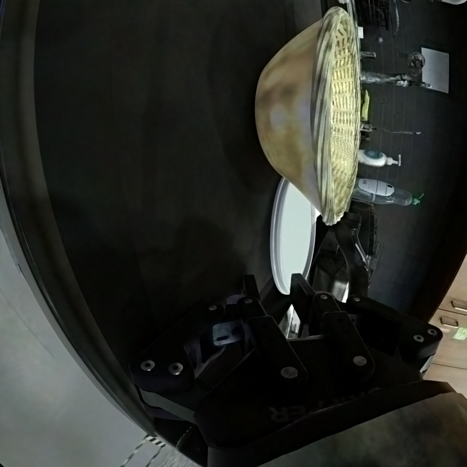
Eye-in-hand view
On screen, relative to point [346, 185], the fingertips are lower.
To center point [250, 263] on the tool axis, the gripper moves 15 millimetres to the left and 14 millimetres up.
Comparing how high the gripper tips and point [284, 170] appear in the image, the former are lower.
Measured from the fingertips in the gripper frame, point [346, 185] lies 92 millimetres to the right, 73 millimetres up and 74 millimetres forward.
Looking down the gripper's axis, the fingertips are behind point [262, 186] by 13 millimetres.
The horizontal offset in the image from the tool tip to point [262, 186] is 7 millimetres to the left.
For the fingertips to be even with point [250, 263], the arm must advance 11 millimetres.
